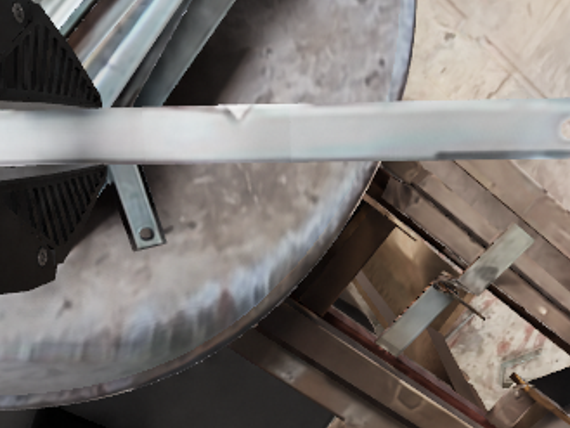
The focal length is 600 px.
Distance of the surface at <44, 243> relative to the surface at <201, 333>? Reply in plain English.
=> The distance is about 14.1 centimeters.
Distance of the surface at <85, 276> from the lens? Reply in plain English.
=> I'd say 31.8 centimeters.
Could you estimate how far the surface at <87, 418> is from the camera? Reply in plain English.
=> Roughly 75.9 centimeters from the viewpoint.
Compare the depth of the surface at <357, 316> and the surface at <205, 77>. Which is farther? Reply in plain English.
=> My answer is the surface at <357, 316>.
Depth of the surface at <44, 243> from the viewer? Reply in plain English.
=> The depth is 16.2 centimeters.
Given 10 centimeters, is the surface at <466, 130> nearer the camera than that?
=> No.
